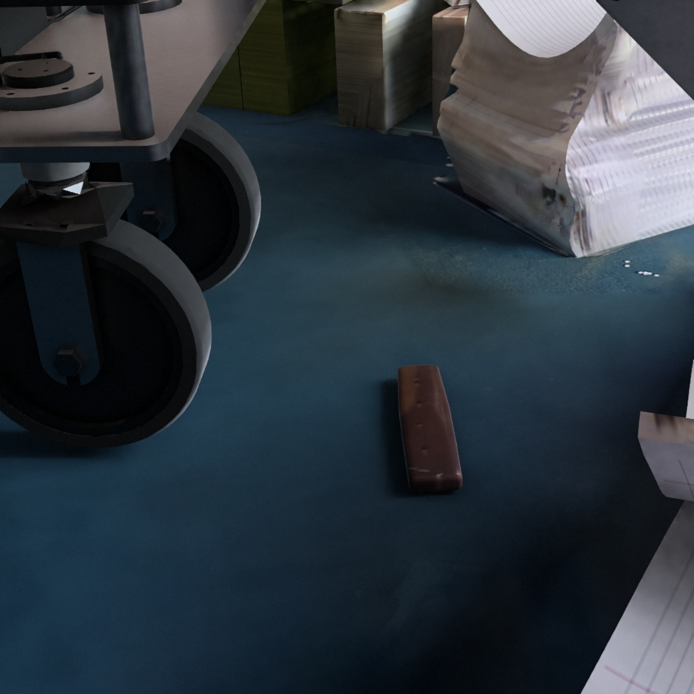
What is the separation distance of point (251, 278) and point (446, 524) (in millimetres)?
436

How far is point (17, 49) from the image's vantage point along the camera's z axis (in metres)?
0.841

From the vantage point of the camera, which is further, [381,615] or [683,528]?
[381,615]

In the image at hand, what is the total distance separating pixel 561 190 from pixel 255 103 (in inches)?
24.90

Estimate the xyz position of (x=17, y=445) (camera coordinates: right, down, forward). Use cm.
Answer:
(-26.6, 8.0, 89.3)

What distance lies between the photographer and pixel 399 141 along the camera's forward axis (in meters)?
1.475

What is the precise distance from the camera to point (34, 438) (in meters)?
0.902

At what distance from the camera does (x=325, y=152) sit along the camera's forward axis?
1.452 metres

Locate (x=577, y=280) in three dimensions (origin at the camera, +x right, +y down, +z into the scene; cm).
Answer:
(23.1, -6.7, 110.7)

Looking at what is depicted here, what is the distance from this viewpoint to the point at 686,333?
1.008 meters

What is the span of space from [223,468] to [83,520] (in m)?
0.113

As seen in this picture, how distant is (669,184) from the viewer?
3.842ft

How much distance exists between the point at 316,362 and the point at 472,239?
0.297 metres

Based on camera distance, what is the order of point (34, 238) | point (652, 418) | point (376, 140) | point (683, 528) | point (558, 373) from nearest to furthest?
point (652, 418)
point (683, 528)
point (34, 238)
point (558, 373)
point (376, 140)

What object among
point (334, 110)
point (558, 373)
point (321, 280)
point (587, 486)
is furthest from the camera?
point (334, 110)

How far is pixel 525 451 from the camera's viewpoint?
33.85 inches

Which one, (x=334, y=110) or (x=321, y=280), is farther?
(x=334, y=110)

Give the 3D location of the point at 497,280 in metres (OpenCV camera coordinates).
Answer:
(0.152, -0.067, 1.114)

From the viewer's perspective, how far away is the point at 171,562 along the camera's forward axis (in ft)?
2.505

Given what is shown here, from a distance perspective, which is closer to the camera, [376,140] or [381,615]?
[381,615]

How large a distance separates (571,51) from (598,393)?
37.8 centimetres

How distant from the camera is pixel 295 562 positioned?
0.758m

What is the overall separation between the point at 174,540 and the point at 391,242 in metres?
0.517
